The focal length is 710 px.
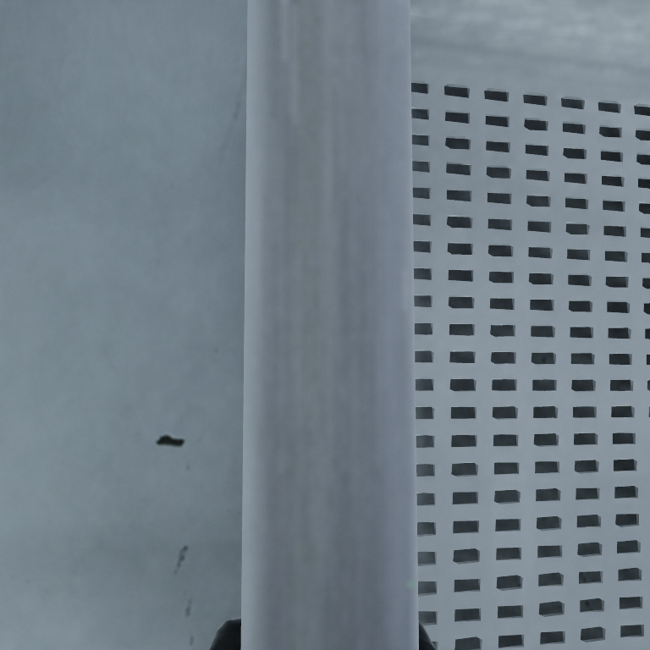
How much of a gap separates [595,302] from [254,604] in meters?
0.151

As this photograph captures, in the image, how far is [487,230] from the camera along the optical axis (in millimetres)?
187

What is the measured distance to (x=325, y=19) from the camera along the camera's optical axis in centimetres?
6.9

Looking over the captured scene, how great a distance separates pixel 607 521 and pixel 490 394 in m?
0.046

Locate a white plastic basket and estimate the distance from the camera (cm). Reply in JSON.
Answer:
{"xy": [343, 483], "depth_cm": 6.5}

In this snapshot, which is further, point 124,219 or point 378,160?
point 124,219

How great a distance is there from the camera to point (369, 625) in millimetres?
64

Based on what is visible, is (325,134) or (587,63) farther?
(587,63)

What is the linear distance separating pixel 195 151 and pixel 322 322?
0.137 meters

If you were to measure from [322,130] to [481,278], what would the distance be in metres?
0.125

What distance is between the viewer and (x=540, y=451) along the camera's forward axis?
185 mm

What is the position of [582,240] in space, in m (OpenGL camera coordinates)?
(0.070, 0.023, -0.194)

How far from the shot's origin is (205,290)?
19.2 centimetres

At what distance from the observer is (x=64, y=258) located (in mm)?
185

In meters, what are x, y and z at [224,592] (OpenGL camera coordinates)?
(-0.027, -0.073, -0.194)

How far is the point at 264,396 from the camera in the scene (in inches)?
2.74

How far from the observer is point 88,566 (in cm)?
18.7
